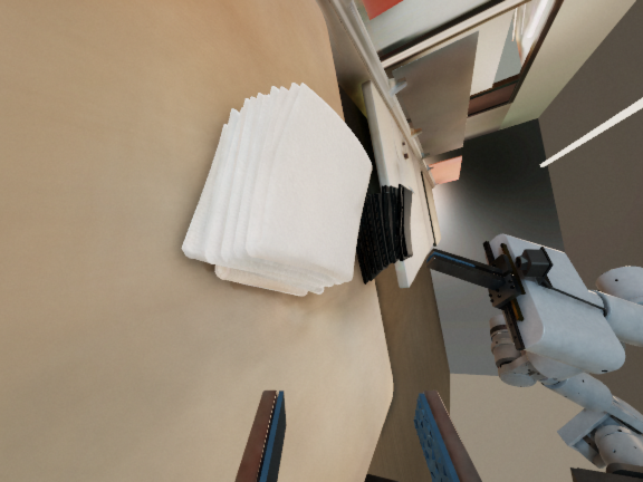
Input: nearer the camera? the folded black towel at x=382, y=263 or the folded white towel at x=310, y=214
Output: The folded white towel
Input: Which lies at the greater depth: the surface at x=60, y=397 or the surface at x=309, y=224?
Output: The surface at x=309, y=224
Input: How far from the camera would you say the surface at x=22, y=334 is?
Output: 12.3 cm
Input: Need depth of the surface at x=127, y=163 from the camera.
Output: 17.5 cm
